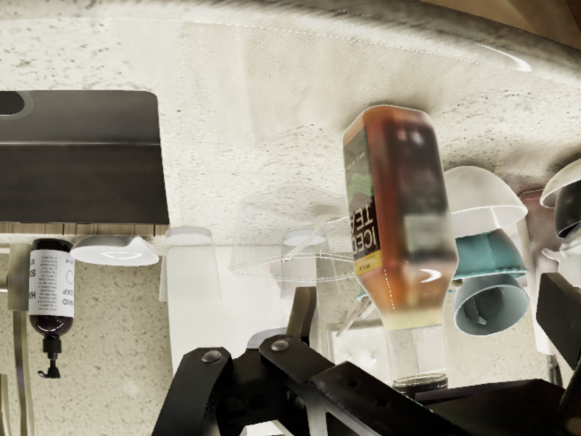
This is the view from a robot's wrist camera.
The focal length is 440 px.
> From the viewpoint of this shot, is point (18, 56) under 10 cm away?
No
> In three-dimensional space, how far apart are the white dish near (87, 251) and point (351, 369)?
64.3 cm
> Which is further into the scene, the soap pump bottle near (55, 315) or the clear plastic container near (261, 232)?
The soap pump bottle
